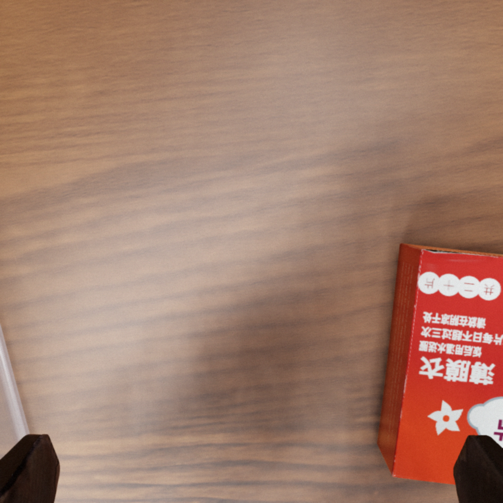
(1) Check the distance from my fingertips to the spot at x=119, y=127. Answer in centimeters.
Solution: 15.2 cm
(2) How far forward along the tool axis does the spot at x=313, y=496 sit relative to the gripper's fingertips? Answer in centimeters.
Solution: 5.7 cm
(3) Camera view: the spot at x=22, y=80 left or right of the gripper?
Solution: Left
(4) In the left-right direction, how far is the spot at x=313, y=496 from the fingers? Answer in centimeters.
Solution: Right: 2.6 cm
(5) Would the spot at x=22, y=80 remain out ahead of the end effector after it moves 9 cm forward?
Solution: Yep
